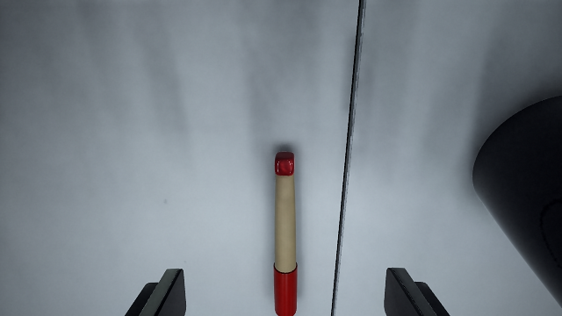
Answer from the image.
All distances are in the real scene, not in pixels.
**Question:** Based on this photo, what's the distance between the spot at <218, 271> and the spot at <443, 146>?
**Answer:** 17.5 cm

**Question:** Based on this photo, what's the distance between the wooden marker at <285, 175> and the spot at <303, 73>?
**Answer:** 5.8 cm

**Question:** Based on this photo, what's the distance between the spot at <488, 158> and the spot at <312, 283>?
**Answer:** 14.7 cm

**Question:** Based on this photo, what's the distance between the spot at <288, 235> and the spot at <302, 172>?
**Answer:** 4.1 cm

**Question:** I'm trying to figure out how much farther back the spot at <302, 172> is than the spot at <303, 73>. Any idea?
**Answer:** 3.0 cm

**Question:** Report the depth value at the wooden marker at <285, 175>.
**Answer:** 20.4 cm

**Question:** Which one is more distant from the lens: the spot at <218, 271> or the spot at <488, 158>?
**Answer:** the spot at <218, 271>

